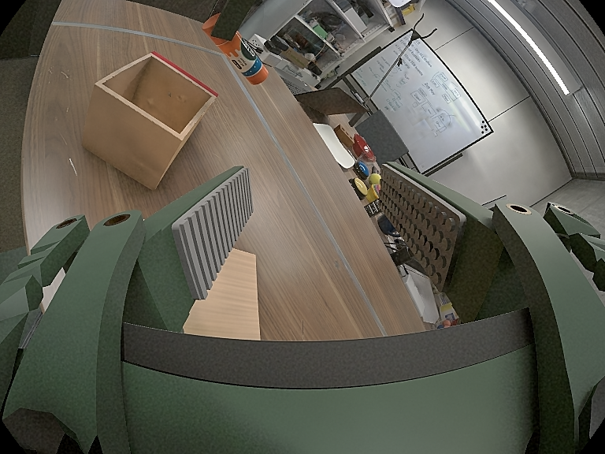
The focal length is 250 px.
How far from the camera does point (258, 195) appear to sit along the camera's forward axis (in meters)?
0.392

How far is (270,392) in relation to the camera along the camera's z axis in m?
0.016

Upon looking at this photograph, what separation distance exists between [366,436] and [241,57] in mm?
298

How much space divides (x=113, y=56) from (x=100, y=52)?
0.089 feet

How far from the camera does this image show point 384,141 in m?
1.812

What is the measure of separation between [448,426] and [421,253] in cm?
6.2

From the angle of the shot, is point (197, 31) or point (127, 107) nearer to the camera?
point (127, 107)

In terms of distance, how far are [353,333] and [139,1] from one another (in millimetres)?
1997

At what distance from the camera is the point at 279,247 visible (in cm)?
37.3

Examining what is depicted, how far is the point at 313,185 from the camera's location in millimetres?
544

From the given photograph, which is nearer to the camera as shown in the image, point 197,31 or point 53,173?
point 53,173

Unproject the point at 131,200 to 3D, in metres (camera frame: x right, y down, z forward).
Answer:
(-0.189, -0.029, 0.227)

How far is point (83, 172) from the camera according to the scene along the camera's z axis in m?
0.190

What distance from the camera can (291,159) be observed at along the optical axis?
52.9 cm

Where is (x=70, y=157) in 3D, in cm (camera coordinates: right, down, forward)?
(-25.8, -7.8, 17.9)

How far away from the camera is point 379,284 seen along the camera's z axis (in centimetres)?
56.3

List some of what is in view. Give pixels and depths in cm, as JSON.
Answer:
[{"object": "orange glue stick", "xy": [248, 69], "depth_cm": 24.1}, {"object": "black laptop", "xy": [335, 99], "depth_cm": 86.3}, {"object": "drawer", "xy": [170, 98], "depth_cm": 26.5}]
